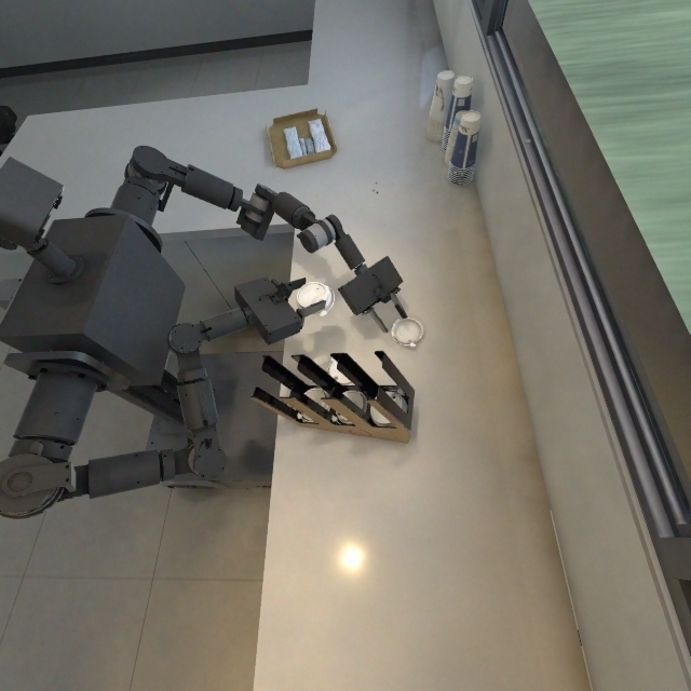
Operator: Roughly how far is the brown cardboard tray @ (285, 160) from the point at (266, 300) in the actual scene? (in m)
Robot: Around 0.898 m, point to point.
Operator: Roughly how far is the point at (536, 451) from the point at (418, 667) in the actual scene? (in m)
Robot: Around 0.523 m, point to point.
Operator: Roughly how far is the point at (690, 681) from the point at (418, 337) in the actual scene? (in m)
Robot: Around 0.784 m, point to point.
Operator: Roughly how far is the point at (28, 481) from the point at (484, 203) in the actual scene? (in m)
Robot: Around 1.354 m, point to point.
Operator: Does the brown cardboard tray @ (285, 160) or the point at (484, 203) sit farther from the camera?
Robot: The brown cardboard tray @ (285, 160) is farther.
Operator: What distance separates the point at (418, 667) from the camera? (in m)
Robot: It's 0.730 m away.
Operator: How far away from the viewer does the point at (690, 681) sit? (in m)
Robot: About 0.469 m from the camera.
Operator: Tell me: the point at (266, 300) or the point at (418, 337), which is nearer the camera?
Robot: The point at (266, 300), I think.
